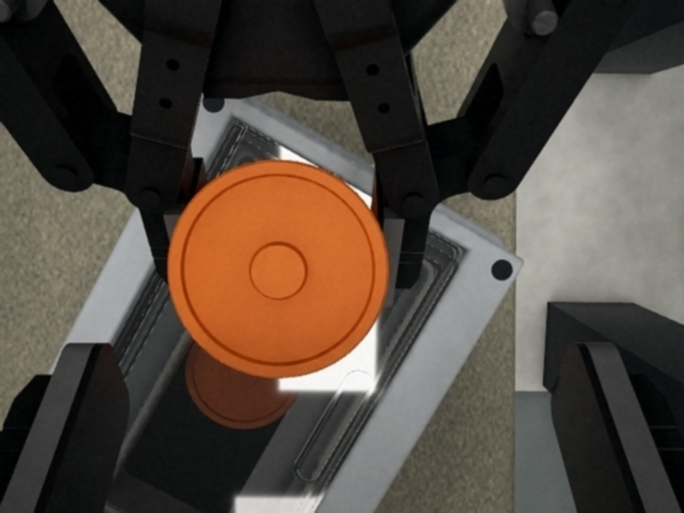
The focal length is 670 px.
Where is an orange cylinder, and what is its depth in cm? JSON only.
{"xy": [269, 255], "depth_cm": 14.5}
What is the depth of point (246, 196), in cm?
14.5
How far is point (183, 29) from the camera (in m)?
0.118
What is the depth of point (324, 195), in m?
0.145
